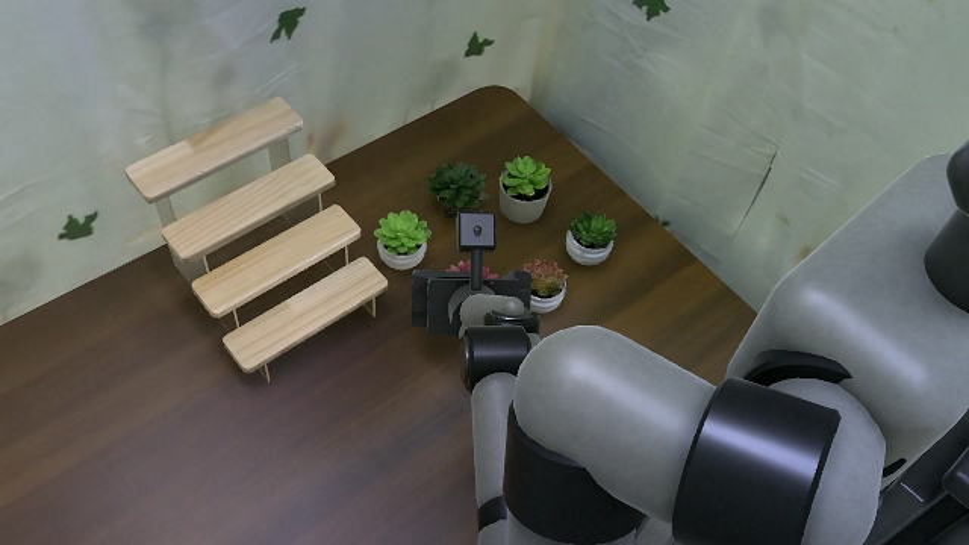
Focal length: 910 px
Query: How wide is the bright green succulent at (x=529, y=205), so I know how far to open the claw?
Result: 7.1 cm
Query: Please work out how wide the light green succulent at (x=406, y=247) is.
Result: 7.1 cm
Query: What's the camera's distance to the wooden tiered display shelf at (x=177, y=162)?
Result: 100.0 cm
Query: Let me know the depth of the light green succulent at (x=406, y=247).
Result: 113.7 cm
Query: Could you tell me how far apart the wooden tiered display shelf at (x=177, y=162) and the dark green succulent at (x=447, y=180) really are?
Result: 35.0 cm
